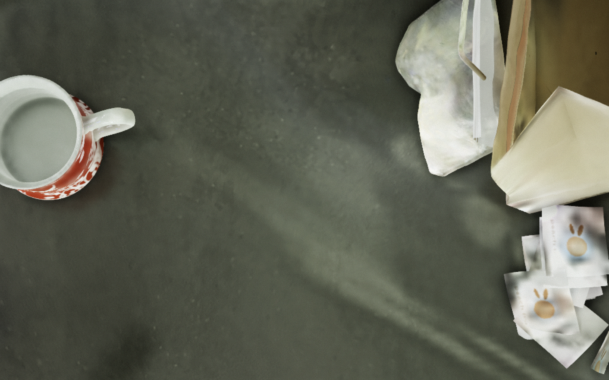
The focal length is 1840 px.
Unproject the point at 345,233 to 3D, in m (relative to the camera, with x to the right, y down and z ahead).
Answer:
(0.034, 0.036, 1.526)

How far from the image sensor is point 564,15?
1527 mm

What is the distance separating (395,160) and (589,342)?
8.61 inches

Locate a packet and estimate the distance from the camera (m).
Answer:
(578, 234), 1.496 m

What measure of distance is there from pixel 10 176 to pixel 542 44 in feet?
1.495

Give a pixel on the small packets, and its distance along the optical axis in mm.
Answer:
(554, 345), 1501 mm

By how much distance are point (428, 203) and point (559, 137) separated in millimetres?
248

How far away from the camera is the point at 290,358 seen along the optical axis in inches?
59.83

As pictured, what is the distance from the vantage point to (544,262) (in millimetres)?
1502

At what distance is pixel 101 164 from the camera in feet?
5.076

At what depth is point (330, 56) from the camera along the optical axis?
1.541 m

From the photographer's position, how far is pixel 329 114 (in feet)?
5.040

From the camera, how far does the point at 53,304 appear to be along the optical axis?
5.050 feet

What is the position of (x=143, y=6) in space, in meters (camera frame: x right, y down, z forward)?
(-0.136, -0.156, 1.557)

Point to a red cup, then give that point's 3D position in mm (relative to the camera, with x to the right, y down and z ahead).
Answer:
[37,121], at (-225, -58, 1547)

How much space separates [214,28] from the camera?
1.550m

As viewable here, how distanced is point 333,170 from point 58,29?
26.4 cm
